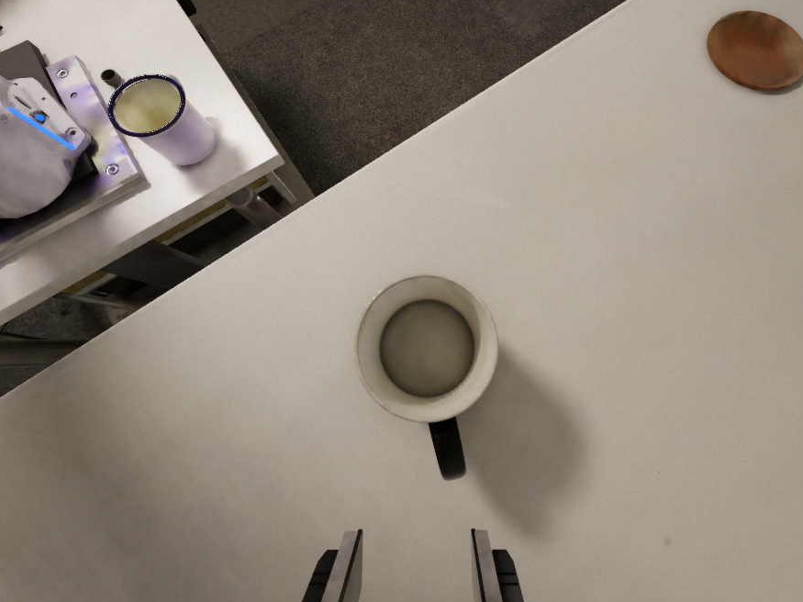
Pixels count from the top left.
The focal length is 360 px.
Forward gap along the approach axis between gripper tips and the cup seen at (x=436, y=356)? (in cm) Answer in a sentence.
The cup seen at (x=436, y=356) is 15.7 cm ahead.
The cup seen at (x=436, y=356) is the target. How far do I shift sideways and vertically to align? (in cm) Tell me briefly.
0.9 cm right and 3.8 cm up.
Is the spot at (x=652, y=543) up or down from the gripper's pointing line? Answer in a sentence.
Move the gripper down.
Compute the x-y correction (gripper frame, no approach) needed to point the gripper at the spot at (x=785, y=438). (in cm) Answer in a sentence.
Move the gripper 29.2 cm right and 2.8 cm down.
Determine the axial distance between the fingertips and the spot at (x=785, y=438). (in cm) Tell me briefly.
The spot at (x=785, y=438): 15.8 cm.
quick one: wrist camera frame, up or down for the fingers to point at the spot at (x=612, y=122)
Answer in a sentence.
Head up to aim at the spot at (x=612, y=122).
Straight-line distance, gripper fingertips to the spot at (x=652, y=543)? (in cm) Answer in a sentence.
It's 24.3 cm.
